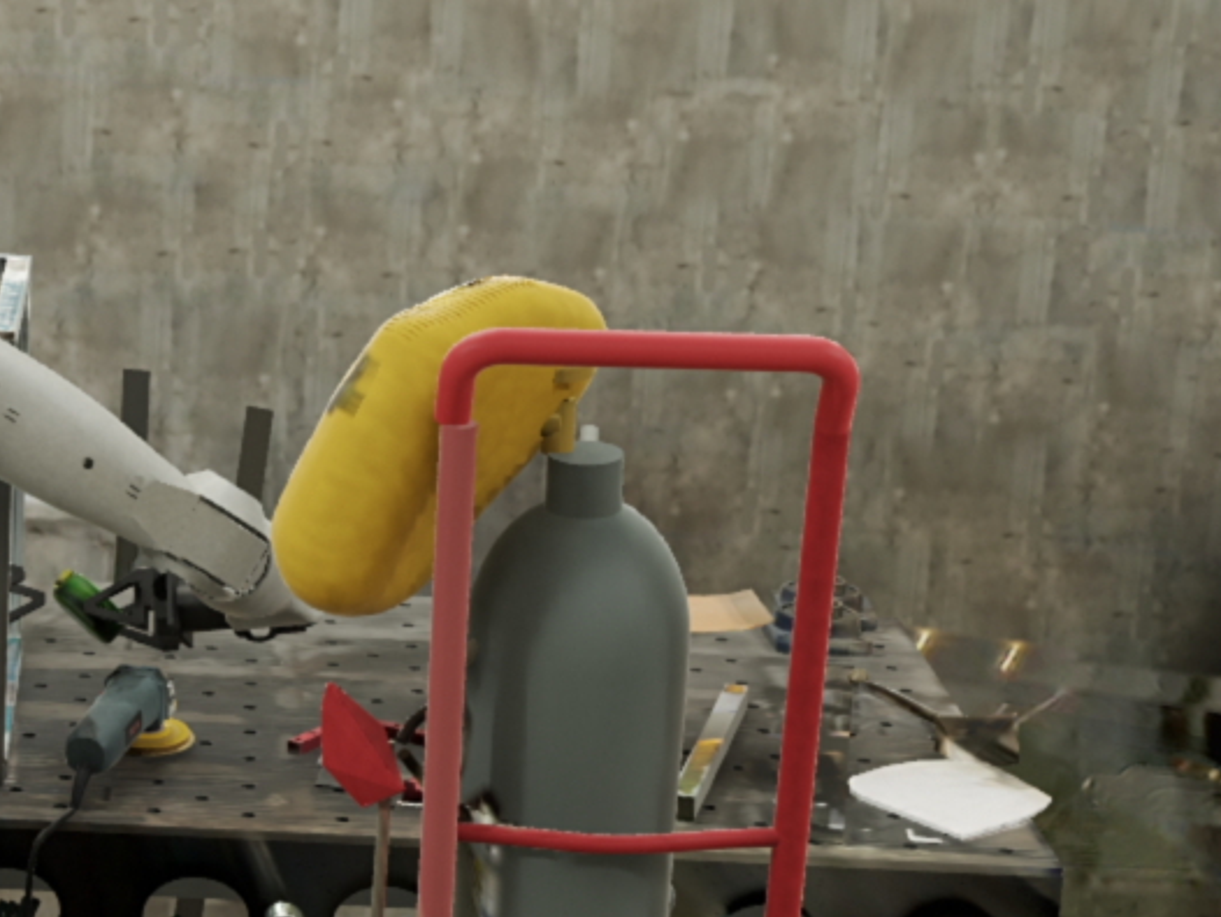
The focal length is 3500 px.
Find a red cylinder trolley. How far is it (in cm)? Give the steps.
Pixel: (839, 409)
Edges: (420, 855), (802, 896)
Size in pixels = √((802 - 420)² + (896 - 855)²) = 384 px
Real size ≈ 35.5 cm
Depth = focal length × real size / size in pixels = 3500 × 35.5 / 384 = 323.6 cm
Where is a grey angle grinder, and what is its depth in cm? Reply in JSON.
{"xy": [149, 727], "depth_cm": 388.0}
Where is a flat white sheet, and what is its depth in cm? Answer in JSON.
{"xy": [962, 802], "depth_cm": 382.6}
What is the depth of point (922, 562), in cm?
535.8
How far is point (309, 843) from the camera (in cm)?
366.4
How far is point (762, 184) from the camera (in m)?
5.23
